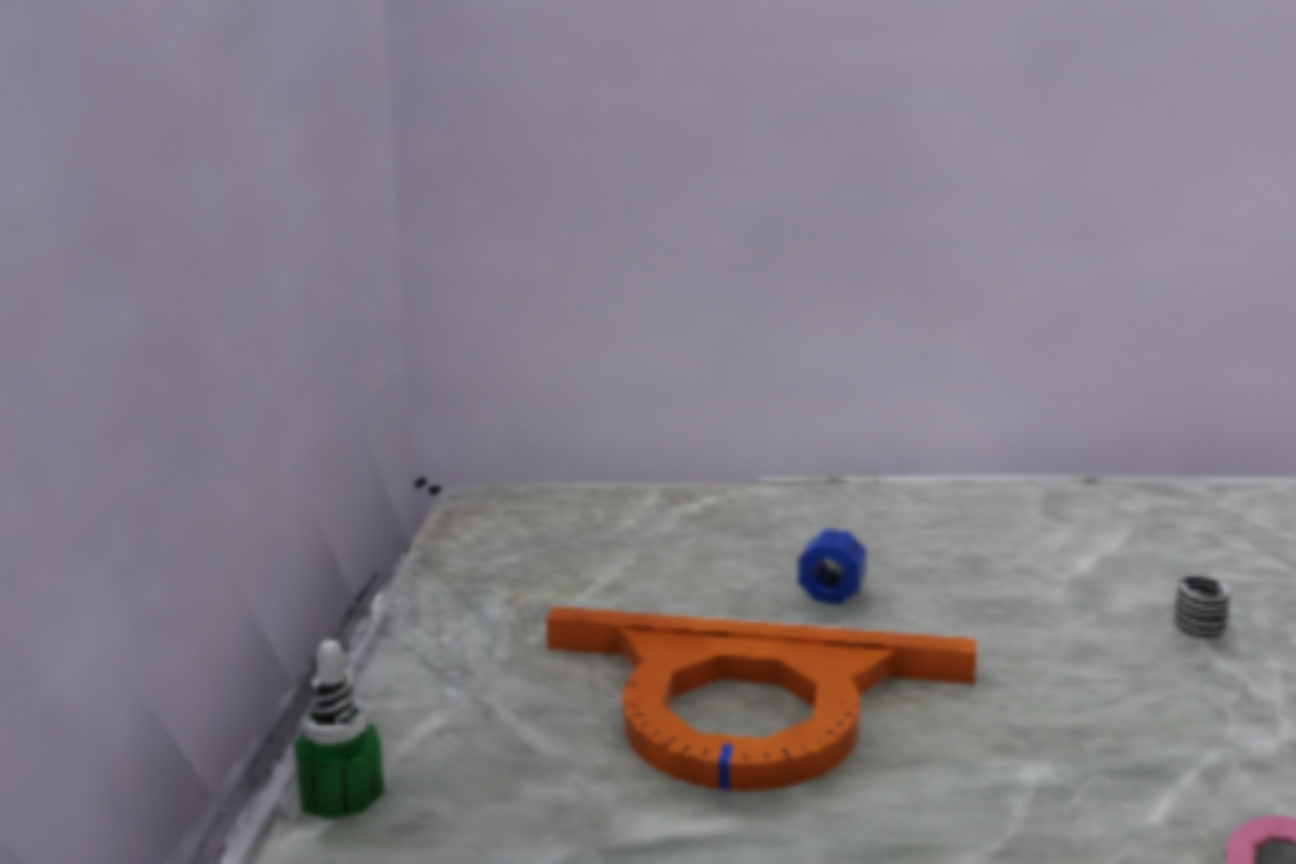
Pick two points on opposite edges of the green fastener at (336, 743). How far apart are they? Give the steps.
Real size ≈ 6.4 cm
Edges: (328, 640), (343, 815)
Size in pixels = √((343 - 328)² + (815 - 640)²) = 176 px
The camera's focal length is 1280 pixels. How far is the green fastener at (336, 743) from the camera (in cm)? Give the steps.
Distance = focal length × real size / size in pixels = 1280 × 6.4 / 176 = 46.5 cm
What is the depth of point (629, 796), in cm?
47.5
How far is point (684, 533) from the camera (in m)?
0.718
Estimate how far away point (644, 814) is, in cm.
46.4
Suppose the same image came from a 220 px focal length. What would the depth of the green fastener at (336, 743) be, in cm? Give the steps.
Distance = focal length × real size / size in pixels = 220 × 6.4 / 176 = 8.0 cm
